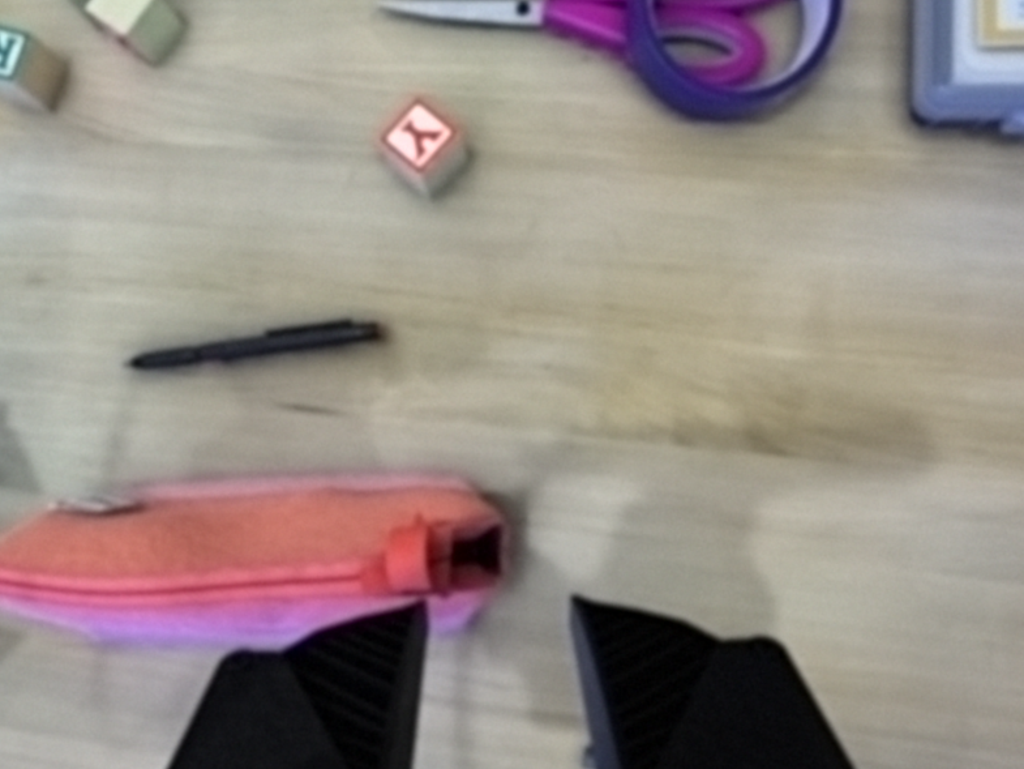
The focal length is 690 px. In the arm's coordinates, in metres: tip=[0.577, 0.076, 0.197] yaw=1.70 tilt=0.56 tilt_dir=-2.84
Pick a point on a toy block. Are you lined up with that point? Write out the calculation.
Toy block: at (17, 51)
Where the gripper would land: (527, 557)
Offset right in the picture ~ -0.256 m
Offset up in the picture ~ 0.268 m
Picture right, in the arm's axes = (cos(yaw), sin(yaw)) = (cos(1.70), sin(1.70)) = (-0.129, 0.992)
Picture up, in the arm's axes = (-sin(yaw), cos(yaw)) = (-0.992, -0.129)
Move = offset right * picture right + offset up * picture up = -0.256 * (-0.129, 0.992) + 0.268 * (-0.992, -0.129) = (-0.233, -0.289) m
Goal = tip + move = (0.577, 0.076) + (-0.233, -0.289) = (0.344, -0.213) m
Length of the move = sqrt((-0.233)**2 + (-0.289)**2) = 0.371 m
Lined up (within 0.02 m)? 0.371 >= 0.02, so no
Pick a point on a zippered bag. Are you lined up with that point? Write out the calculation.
Zippered bag: at (449, 545)
Where the gripper would land: (527, 557)
Offset right in the picture ~ -0.024 m
Offset up in the picture ~ 0.009 m
Picture right, in the arm's axes = (cos(yaw), sin(yaw)) = (cos(1.70), sin(1.70)) = (-0.129, 0.992)
Picture up, in the arm's axes = (-sin(yaw), cos(yaw)) = (-0.992, -0.129)
Move = offset right * picture right + offset up * picture up = -0.024 * (-0.129, 0.992) + 0.009 * (-0.992, -0.129) = (-0.006, -0.025) m
Goal = tip + move = (0.577, 0.076) + (-0.006, -0.025) = (0.571, 0.051) m
Length of the move = sqrt((-0.006)**2 + (-0.025)**2) = 0.026 m
Lined up (within 0.02 m)? 0.026 >= 0.02, so no
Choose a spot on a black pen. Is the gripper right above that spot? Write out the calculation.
Black pen: at (148, 360)
Where the gripper would land: (527, 557)
Offset right in the picture ~ -0.190 m
Offset up in the picture ~ 0.103 m
Picture right, in the arm's axes = (cos(yaw), sin(yaw)) = (cos(1.70), sin(1.70)) = (-0.129, 0.992)
Picture up, in the arm's axes = (-sin(yaw), cos(yaw)) = (-0.992, -0.129)
Move = offset right * picture right + offset up * picture up = -0.190 * (-0.129, 0.992) + 0.103 * (-0.992, -0.129) = (-0.078, -0.202) m
Goal = tip + move = (0.577, 0.076) + (-0.078, -0.202) = (0.499, -0.126) m
Length of the move = sqrt((-0.078)**2 + (-0.202)**2) = 0.217 m
Lined up (within 0.02 m)? 0.217 >= 0.02, so no
